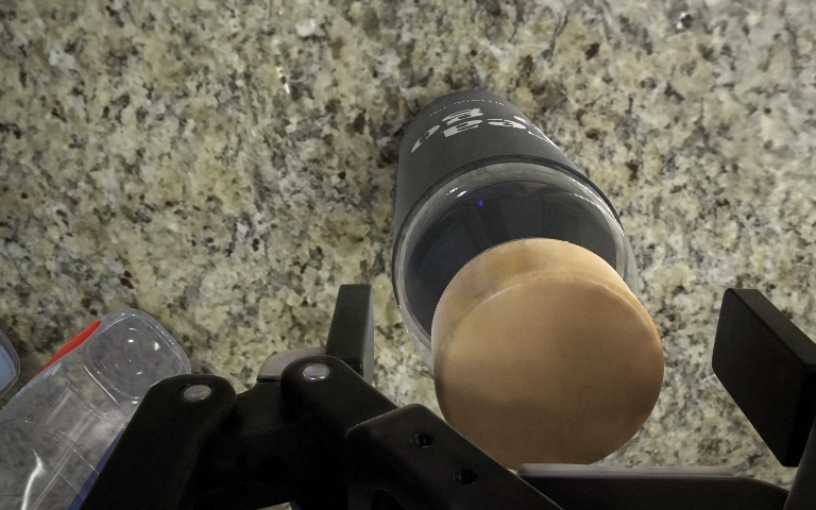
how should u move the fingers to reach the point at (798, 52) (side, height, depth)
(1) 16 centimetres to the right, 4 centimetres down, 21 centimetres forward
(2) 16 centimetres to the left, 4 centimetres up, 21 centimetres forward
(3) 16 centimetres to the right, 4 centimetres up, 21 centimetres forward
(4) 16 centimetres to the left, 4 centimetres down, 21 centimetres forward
3
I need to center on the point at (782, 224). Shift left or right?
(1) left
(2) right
2
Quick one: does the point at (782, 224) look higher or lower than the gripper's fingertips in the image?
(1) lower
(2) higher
2
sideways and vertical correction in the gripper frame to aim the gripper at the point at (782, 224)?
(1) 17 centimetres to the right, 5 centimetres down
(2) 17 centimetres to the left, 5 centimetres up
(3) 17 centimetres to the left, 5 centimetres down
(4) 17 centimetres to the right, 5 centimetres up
1
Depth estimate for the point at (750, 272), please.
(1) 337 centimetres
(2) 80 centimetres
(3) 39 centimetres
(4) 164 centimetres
3
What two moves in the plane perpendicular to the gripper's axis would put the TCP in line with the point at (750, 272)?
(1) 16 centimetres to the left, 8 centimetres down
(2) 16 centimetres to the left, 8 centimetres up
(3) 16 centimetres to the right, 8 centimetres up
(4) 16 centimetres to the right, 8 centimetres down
4
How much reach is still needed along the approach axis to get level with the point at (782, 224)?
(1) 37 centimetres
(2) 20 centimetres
2
